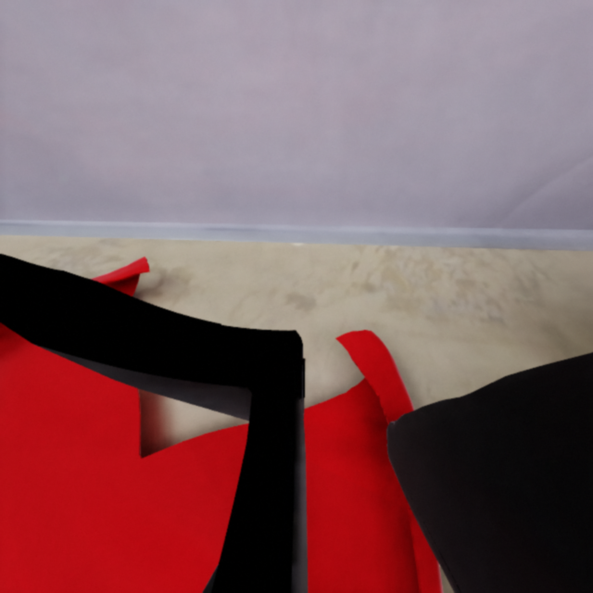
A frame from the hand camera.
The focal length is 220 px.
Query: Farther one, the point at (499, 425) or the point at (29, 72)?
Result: the point at (29, 72)
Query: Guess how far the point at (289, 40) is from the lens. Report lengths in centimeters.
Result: 14.0 cm
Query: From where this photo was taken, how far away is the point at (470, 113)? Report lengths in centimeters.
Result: 16.6 cm
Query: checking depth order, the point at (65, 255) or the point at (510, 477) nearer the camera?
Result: the point at (510, 477)
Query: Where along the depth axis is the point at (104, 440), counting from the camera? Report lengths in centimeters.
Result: 9.8 cm
